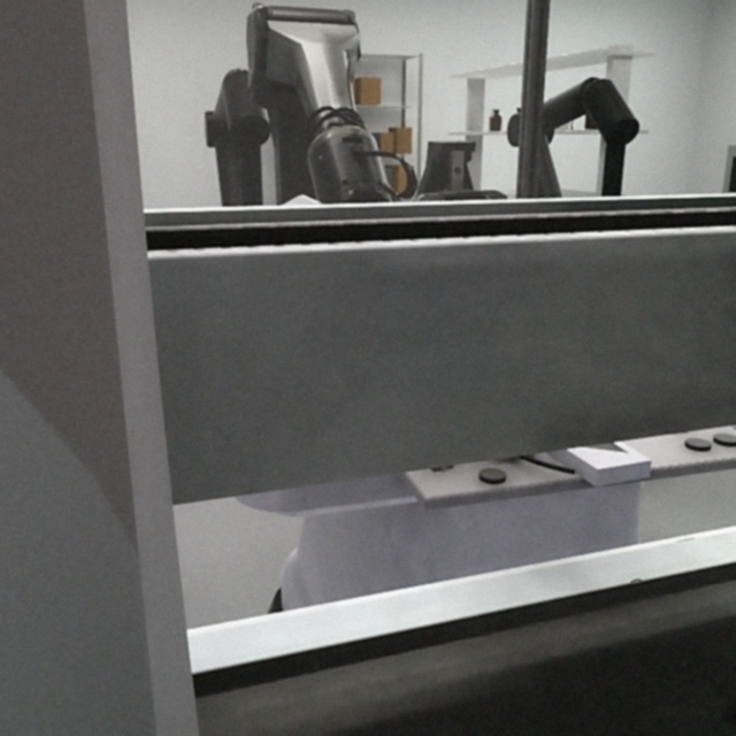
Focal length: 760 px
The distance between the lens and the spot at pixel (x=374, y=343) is 28 cm.
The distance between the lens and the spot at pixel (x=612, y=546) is 102 cm.
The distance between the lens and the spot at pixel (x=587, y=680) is 34 cm.
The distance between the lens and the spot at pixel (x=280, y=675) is 34 cm.
